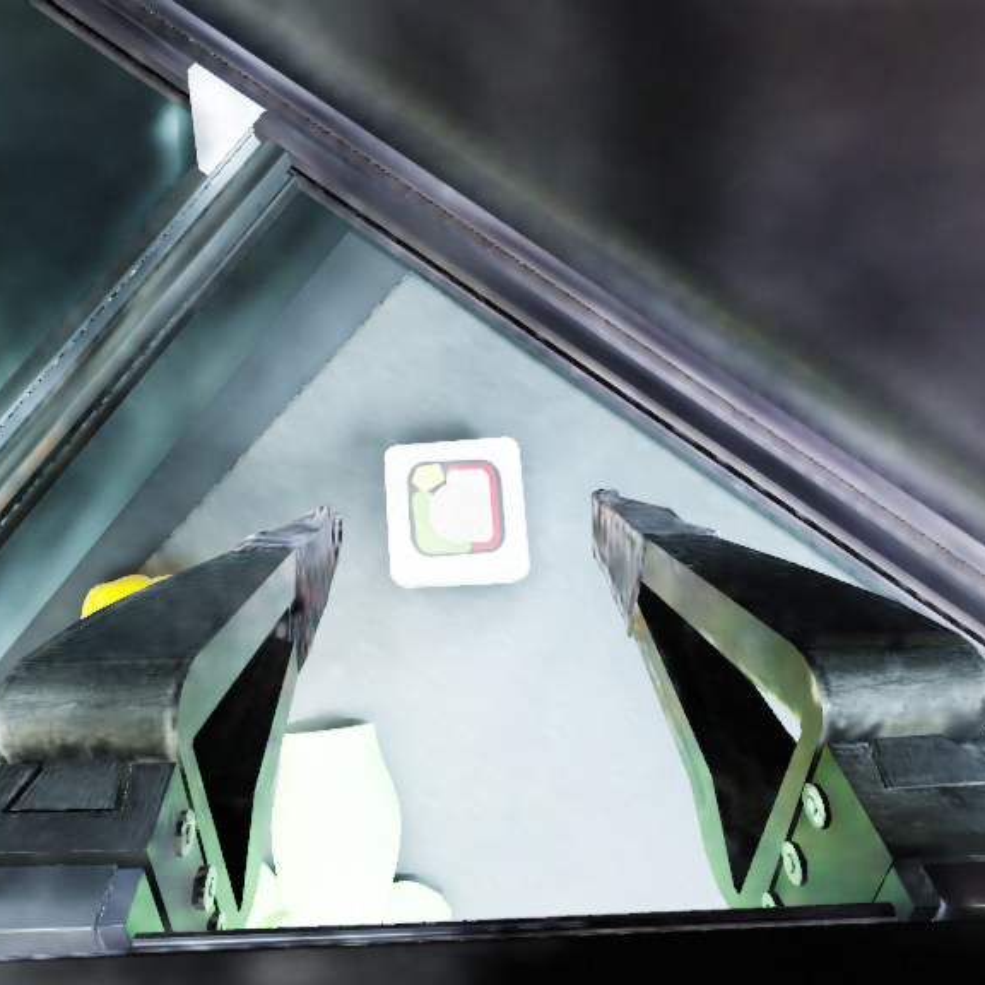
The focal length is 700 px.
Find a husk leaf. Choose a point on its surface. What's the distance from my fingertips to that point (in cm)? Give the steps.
Where the fingertips would meet: at (463, 516), depth: about 15.6 cm
Husk leaf: at (358, 838), depth: about 18.4 cm
Forward = object depth - fingertip depth = 18.4 - 15.6 = 2.8 cm
Right of the fingertips: about -2.7 cm
Down from the fingertips: about 8.6 cm
Total distance = sqrt(forward^2 + right^2 + down^2) = sqrt(2.8^2 + (-2.7)^2 + 8.6^2) = 9.4 cm
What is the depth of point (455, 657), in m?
0.20
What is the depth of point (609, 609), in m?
0.21
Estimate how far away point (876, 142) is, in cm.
11.7
